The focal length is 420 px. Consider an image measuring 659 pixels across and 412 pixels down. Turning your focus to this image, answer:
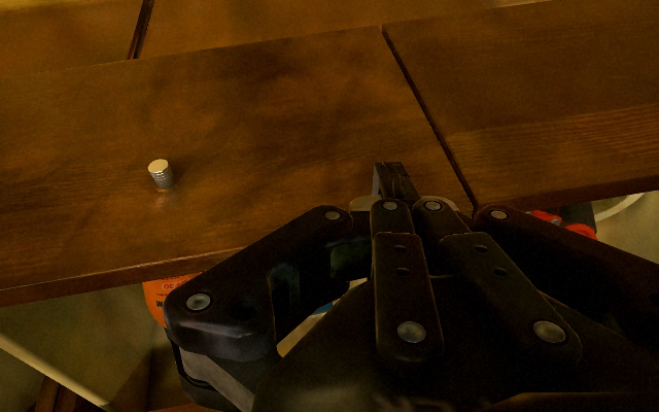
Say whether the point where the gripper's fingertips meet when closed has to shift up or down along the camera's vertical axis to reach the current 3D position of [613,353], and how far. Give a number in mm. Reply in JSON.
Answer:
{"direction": "down", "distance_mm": 38}

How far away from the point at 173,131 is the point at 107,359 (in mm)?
268

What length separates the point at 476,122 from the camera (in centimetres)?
28.0

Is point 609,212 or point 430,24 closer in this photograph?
point 430,24

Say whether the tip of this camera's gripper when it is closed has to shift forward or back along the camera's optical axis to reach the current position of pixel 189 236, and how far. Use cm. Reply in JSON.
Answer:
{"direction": "forward", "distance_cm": 5.8}

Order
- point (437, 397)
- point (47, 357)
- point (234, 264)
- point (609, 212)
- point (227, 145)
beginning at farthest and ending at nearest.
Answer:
point (609, 212) > point (47, 357) > point (227, 145) > point (234, 264) > point (437, 397)

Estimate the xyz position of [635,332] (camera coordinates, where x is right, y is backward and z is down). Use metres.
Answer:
(0.067, -0.092, 0.028)

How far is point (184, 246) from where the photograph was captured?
22.7 centimetres

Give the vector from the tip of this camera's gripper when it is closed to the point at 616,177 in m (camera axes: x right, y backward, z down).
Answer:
(0.141, -0.066, -0.007)

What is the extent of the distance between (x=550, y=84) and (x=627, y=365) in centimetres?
27.3

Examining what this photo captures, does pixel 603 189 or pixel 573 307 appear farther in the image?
pixel 603 189

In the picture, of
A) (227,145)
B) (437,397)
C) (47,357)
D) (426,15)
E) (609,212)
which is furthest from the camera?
(426,15)

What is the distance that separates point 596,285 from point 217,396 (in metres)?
0.096

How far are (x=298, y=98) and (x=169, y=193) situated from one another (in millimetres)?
118

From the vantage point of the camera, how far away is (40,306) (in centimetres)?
33.3

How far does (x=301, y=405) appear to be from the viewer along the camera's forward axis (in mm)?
70

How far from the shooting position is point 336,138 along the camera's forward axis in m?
0.279

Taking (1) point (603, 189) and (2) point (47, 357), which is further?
(2) point (47, 357)

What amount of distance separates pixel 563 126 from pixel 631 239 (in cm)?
36.9

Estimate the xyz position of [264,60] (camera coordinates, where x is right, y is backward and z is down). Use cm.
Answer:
(-5.5, -35.0, -12.2)

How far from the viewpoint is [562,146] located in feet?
0.850

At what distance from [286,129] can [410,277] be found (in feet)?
0.704

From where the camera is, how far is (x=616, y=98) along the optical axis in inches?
11.30

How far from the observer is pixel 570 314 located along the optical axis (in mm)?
91

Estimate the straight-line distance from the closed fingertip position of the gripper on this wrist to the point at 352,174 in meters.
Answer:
0.083

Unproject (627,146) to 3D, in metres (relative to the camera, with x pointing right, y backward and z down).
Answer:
(0.182, -0.255, -0.036)

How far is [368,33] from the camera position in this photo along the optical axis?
1.211 ft
